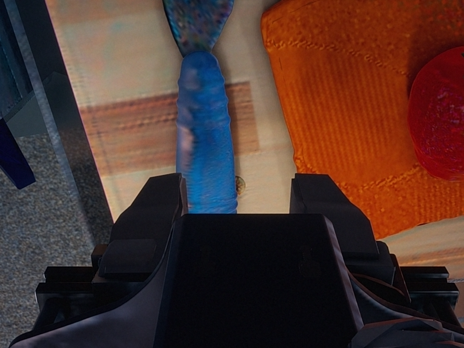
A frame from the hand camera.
Where do I need to move, side to side and up and down, to be pointing at pixel column 455, row 94 (inches)? Jog 2.4 in to the right and 1.4 in up.
Please give the horizontal and the vertical move that line up the jaws with pixel column 272, row 53. Report lengths in inches. Adjust 0.4 in to the right and 1.6 in up.
Tell me how much farther the gripper must advance to line up with pixel column 455, row 94. Report lengths in inches. Estimated 0.3 in.
Project the fingertip-to-pixel column 127, row 52 vector onto the approach axis: how long is it (inches)? 1.8 in in the pointing direction.
sideways offset pixel column 127, row 52 vs gripper
Report lengths in inches. Looks like 1.6 in to the left.
